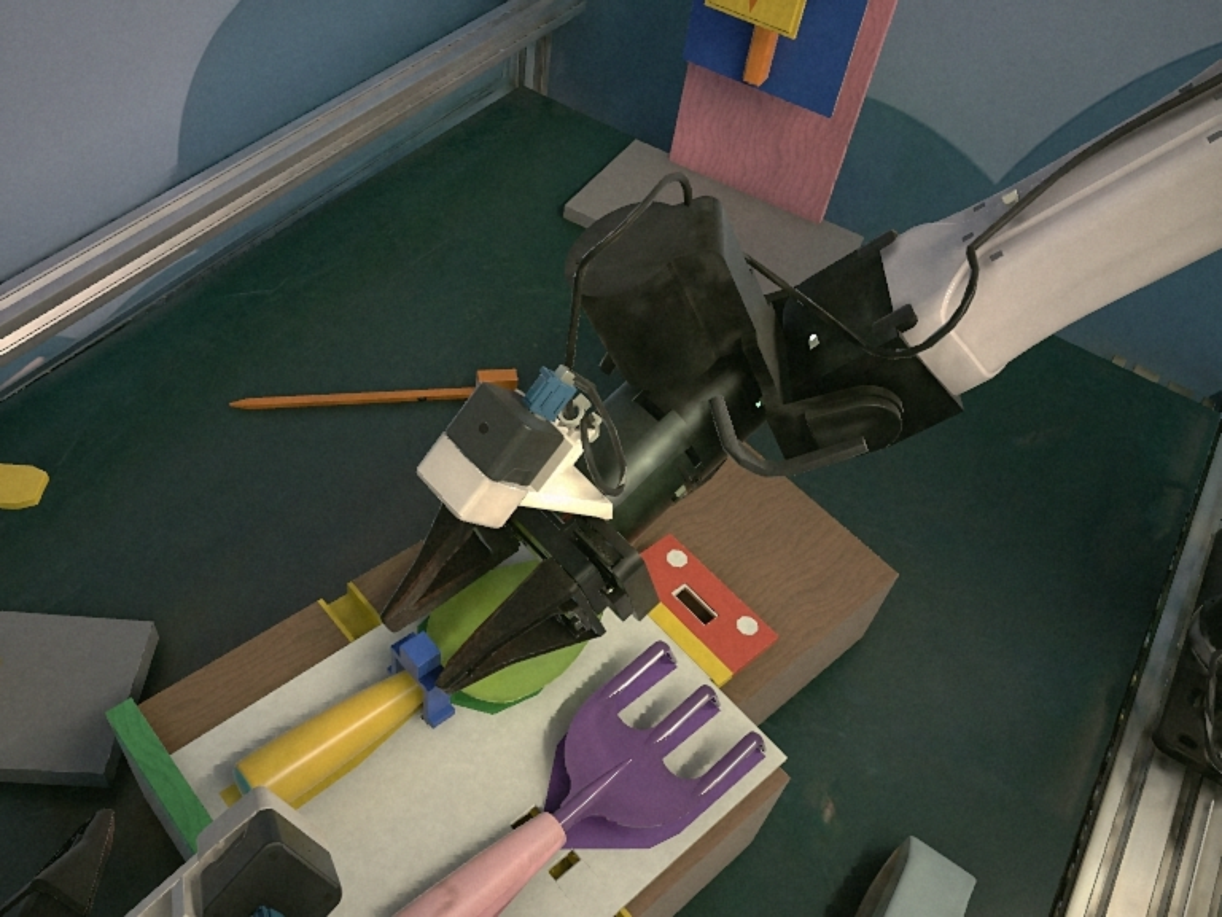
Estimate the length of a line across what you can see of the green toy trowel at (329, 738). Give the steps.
Physical size ≈ 2.4 cm
Endpoints: (314, 716), (345, 762)
Size in the image = √((345 − 314)² + (762 − 716)²) = 55 px
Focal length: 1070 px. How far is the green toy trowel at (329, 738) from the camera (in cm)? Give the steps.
Depth = focal length × physical size / size in the image = 1070 × 2.4 / 55 = 46.7 cm
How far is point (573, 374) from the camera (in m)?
0.411
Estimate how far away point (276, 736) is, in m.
0.491
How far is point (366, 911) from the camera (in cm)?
44.7
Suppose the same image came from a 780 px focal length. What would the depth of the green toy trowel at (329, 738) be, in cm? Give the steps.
Depth = focal length × physical size / size in the image = 780 × 2.4 / 55 = 34.0 cm
